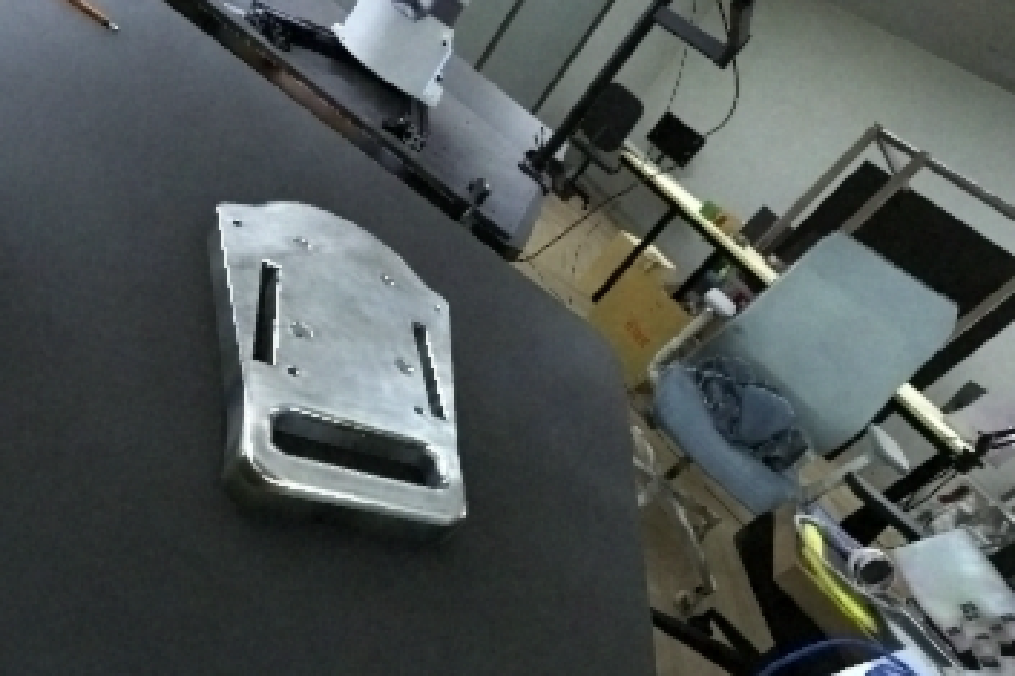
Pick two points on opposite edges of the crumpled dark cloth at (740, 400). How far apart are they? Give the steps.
Real span: about 37.4 cm
Opposite edges: (707, 359), (792, 465)
Span in the image = sqrt((792 - 707)^2 + (465 - 359)^2) = 136 px
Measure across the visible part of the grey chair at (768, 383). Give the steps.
Real span: about 66.1 cm
Opposite edges: (709, 291), (837, 488)
Span in the image = sqrt((837 - 709)^2 + (488 - 291)^2) = 235 px
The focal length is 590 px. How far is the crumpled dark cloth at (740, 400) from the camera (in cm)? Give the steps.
Depth = focal length * real span / span in the image = 590 * 37.4 / 136 = 162.2 cm
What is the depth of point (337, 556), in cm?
27.1
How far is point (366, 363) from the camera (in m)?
0.360
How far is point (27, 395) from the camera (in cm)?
23.9
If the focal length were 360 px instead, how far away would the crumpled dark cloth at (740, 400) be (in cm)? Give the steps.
Depth = focal length * real span / span in the image = 360 * 37.4 / 136 = 99.0 cm
